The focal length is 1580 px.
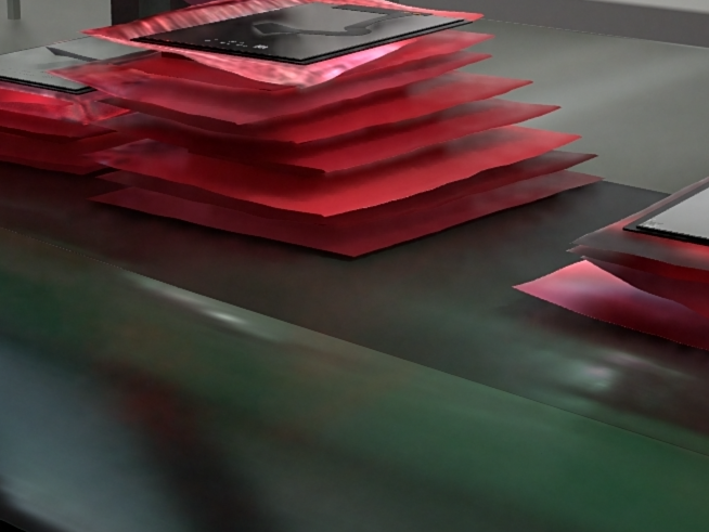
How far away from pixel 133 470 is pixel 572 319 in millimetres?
310

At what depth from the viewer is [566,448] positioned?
0.734 meters

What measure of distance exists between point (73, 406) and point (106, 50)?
60.7 cm

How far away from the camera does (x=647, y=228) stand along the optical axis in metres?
0.856

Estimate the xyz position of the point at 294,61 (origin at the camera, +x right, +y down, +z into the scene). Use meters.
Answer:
(-0.039, -0.131, 1.012)

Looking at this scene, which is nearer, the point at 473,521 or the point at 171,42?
the point at 473,521

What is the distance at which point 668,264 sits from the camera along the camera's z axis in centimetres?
85.7

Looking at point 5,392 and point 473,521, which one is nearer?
point 473,521

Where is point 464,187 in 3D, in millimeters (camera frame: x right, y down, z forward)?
(76, -54, 1100)

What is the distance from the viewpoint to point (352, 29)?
3.679 ft

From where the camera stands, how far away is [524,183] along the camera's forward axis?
3.870 ft

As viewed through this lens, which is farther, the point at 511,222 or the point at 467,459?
the point at 511,222

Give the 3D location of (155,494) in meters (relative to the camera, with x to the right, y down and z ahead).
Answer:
(-0.085, 0.098, 0.676)

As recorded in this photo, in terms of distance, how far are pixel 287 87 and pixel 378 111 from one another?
0.316 ft

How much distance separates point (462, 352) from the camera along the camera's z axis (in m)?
0.849

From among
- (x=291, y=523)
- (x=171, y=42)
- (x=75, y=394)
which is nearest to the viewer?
(x=291, y=523)

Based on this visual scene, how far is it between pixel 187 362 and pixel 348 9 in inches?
18.51

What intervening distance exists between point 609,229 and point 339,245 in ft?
0.698

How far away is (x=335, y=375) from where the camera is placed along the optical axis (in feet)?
2.667

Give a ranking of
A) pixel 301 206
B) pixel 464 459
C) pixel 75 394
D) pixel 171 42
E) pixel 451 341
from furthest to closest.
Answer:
pixel 171 42 → pixel 301 206 → pixel 451 341 → pixel 75 394 → pixel 464 459

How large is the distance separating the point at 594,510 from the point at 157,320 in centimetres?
31.0

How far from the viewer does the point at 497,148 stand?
1.148 meters

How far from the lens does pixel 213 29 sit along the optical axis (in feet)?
3.648
